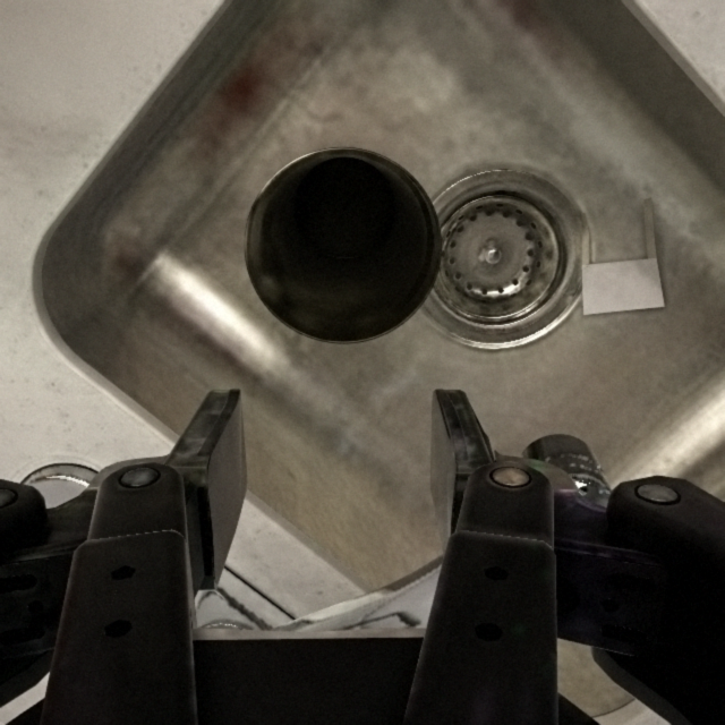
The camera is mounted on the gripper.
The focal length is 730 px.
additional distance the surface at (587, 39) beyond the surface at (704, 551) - 30.6 centimetres
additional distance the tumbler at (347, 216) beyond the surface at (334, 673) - 37.8 centimetres
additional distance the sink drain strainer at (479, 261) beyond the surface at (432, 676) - 43.5 centimetres
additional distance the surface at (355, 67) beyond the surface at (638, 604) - 33.3 centimetres
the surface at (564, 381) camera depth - 49.1 centimetres
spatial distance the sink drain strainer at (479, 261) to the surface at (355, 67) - 14.9 centimetres
